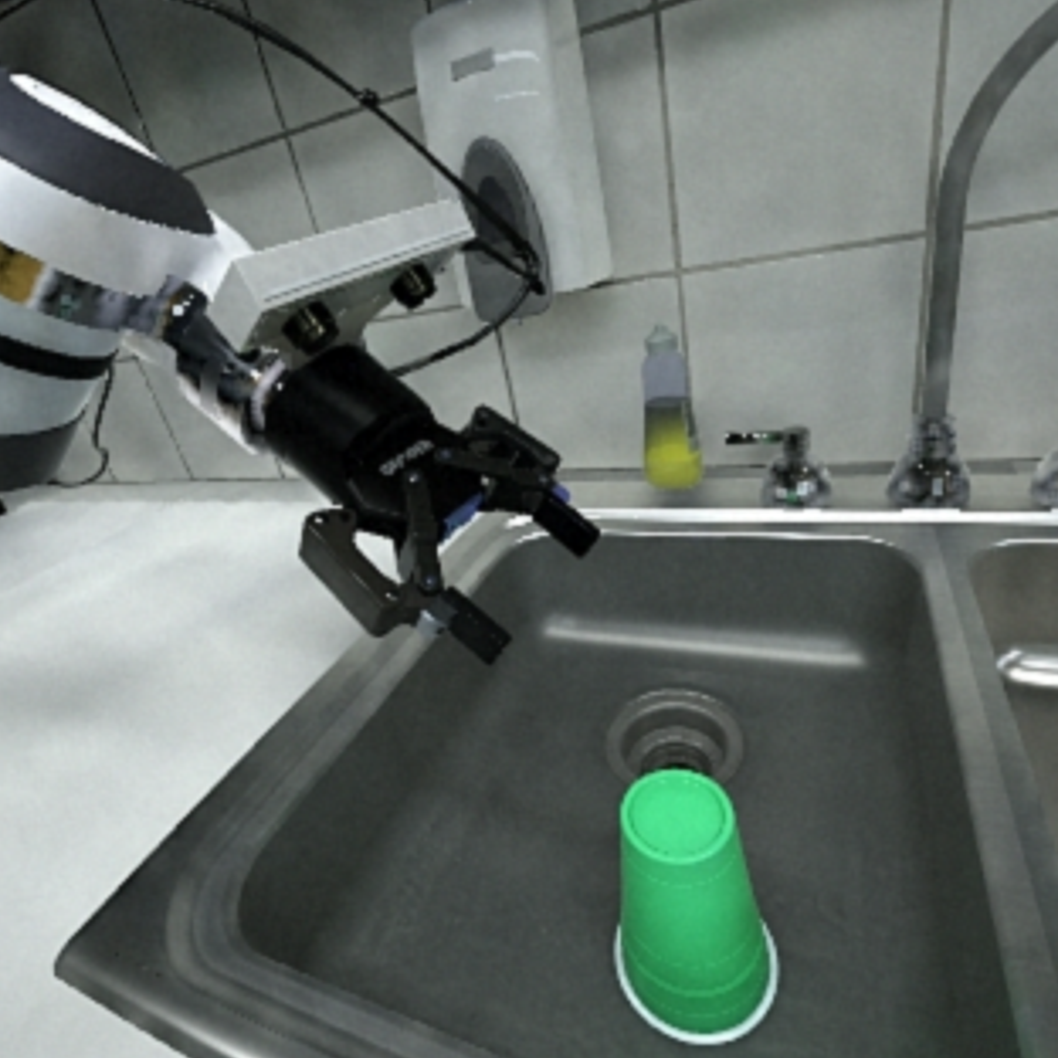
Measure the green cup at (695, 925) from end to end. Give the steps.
Physical span ~ 14.0 cm
Edges: (695, 774), (695, 1044)
Span in the image = 1044 - 774 = 270 px
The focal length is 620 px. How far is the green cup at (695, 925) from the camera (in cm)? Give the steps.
Distance = focal length * physical span / span in the image = 620 * 14.0 / 270 = 32.1 cm
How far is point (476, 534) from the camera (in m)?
0.627
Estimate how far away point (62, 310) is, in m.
0.250
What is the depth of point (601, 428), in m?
0.698
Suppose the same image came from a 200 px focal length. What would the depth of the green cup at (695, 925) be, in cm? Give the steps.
Distance = focal length * physical span / span in the image = 200 * 14.0 / 270 = 10.4 cm
